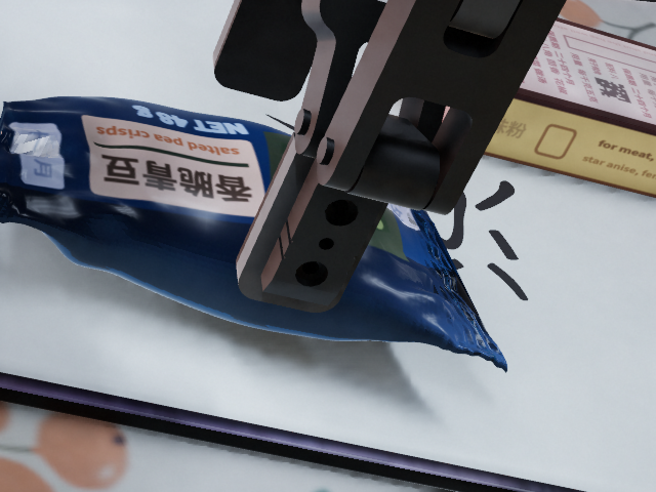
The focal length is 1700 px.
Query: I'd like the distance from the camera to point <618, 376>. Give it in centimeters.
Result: I'd estimate 43 cm.
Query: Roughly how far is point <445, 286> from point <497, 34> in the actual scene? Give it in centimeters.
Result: Roughly 12 cm.
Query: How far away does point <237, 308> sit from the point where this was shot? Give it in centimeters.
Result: Maybe 37 cm.
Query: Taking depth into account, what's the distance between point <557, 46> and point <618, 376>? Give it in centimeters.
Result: About 12 cm apart.
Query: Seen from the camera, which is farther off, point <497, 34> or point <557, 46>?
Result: Point <557, 46> is deeper.
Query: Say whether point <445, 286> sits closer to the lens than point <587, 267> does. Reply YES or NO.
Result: YES.
